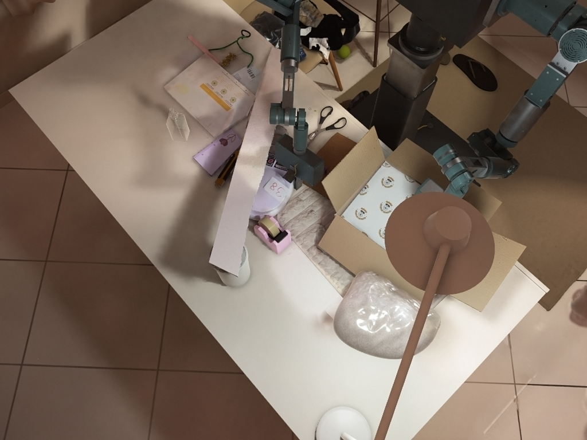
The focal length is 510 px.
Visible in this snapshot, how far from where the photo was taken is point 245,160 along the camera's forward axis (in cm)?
150.1

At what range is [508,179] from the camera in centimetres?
244.9

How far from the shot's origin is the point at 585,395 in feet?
6.803

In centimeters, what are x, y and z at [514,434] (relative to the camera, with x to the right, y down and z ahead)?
(86.8, 84.4, 201.7)

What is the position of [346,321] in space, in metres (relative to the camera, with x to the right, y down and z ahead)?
(0.136, 0.259, 1.315)

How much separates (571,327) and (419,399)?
117.8cm

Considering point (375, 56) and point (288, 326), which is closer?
point (288, 326)

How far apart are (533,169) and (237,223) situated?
5.645ft

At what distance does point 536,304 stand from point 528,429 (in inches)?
20.30

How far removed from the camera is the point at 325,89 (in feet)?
8.714

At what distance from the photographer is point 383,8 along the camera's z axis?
2.868m

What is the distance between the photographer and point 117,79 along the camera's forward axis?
5.779ft

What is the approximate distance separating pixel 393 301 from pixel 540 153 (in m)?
1.598

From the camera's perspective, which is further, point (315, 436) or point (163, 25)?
point (163, 25)

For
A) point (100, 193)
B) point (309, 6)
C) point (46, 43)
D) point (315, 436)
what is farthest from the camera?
point (46, 43)

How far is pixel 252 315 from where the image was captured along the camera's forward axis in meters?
1.446

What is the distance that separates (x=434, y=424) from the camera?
2032 millimetres

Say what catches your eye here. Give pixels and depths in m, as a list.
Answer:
- long pale strip (220, 258): 1.313 m
- pink tape dispenser (278, 243): 1.449 m
- lamp (437, 247): 0.742 m
- flip flop (480, 74): 2.671 m
- orange utility knife (233, 162): 1.618 m
